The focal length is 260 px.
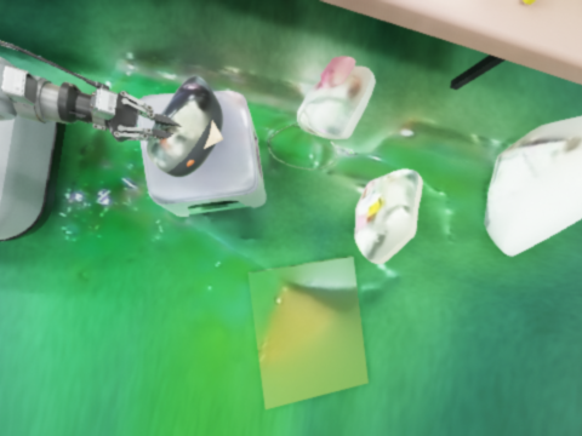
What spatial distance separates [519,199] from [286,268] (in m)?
1.133

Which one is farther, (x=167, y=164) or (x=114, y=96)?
(x=167, y=164)

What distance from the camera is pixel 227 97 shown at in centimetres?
70.2

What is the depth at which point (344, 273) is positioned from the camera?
3.918 feet

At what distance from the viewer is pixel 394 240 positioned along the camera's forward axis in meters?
1.051

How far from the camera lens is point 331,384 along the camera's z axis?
118.0 centimetres

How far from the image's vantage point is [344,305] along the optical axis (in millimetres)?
1193

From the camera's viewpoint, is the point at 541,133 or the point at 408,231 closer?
the point at 408,231

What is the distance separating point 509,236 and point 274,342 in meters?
1.220

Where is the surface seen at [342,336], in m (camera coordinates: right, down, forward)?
(0.238, 0.550, 1.190)

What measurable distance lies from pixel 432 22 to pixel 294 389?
1373 mm

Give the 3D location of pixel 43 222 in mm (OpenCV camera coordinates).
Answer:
(-911, 17, 954)

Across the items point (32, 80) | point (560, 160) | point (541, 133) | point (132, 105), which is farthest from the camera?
point (541, 133)

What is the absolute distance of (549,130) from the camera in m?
1.172

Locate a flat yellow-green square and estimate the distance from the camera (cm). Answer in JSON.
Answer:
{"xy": [301, 354], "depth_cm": 115.6}

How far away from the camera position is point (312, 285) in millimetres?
1167

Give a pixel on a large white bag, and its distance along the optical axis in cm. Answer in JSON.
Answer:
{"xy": [525, 210], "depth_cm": 117.6}

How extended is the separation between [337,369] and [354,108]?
1156mm

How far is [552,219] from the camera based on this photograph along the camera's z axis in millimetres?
1137
